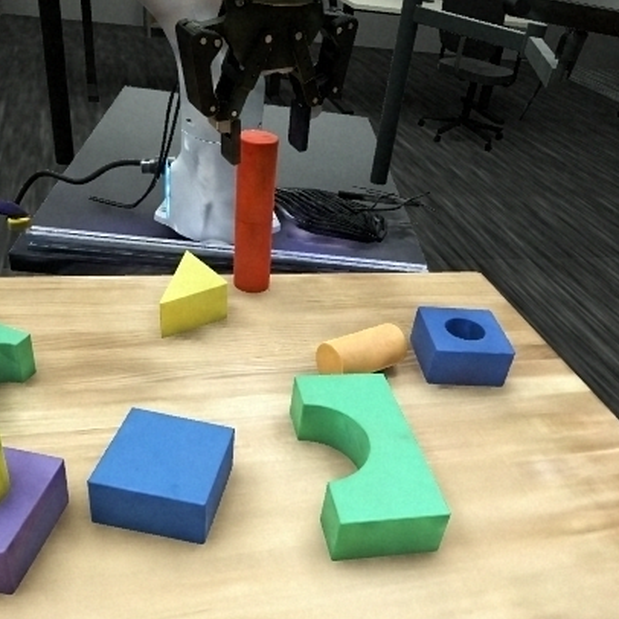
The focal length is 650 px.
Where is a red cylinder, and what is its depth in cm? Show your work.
Location: (252, 195)
Opposite edges: (248, 292), (259, 131)
Span in the image = √((259 - 248)² + (292 - 131)²) = 161 px
Actual span ≈ 15.6 cm
Distance from the camera = focal length × actual span / span in the image = 650 × 15.6 / 161 = 63.0 cm
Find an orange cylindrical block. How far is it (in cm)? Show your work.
Location: (378, 349)
Opposite edges: (317, 366), (405, 340)
Span in the image = √((405 - 317)² + (366 - 340)²) = 92 px
Actual span ≈ 8.3 cm
Distance from the camera = focal length × actual span / span in the image = 650 × 8.3 / 92 = 58.6 cm
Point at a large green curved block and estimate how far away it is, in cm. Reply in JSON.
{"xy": [368, 514], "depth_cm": 40.8}
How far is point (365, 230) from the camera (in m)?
1.04
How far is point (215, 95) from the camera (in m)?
0.49
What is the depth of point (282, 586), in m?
0.40
